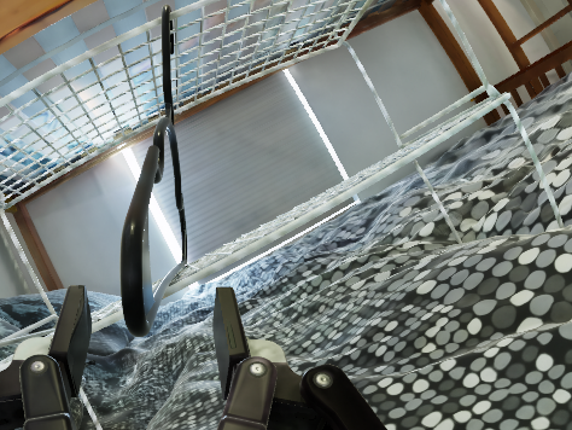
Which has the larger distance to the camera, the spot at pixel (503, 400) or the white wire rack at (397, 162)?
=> white wire rack at (397, 162)
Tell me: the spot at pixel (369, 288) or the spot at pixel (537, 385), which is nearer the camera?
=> spot at pixel (537, 385)
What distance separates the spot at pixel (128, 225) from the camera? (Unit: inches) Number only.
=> 4.9
